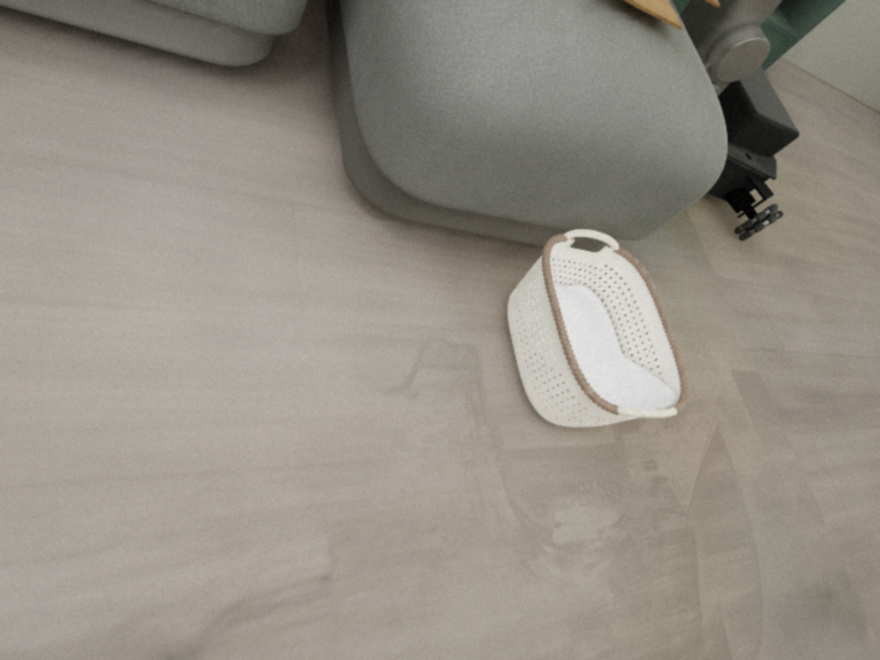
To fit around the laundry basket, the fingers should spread 26.2 centimetres.
